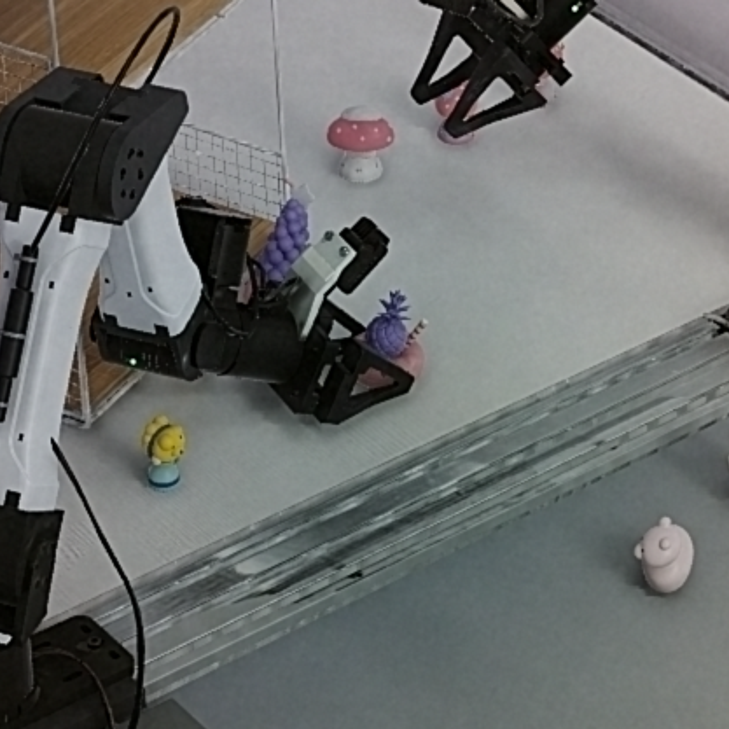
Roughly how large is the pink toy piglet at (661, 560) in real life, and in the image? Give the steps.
True span ≈ 4.3 cm
Edges: (645, 577), (687, 535)
Span in pixels = √((687 − 645)² + (577 − 535)²) = 59 px
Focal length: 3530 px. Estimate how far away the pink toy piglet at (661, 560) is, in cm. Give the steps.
Distance from the camera = focal length × true span / span in pixels = 3530 × 4.3 / 59 = 257.3 cm
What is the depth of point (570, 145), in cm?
298.8
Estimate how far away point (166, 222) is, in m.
2.444
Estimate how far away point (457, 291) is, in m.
2.815
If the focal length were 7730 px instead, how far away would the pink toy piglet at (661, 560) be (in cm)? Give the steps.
Distance from the camera = focal length × true span / span in pixels = 7730 × 4.3 / 59 = 563.4 cm
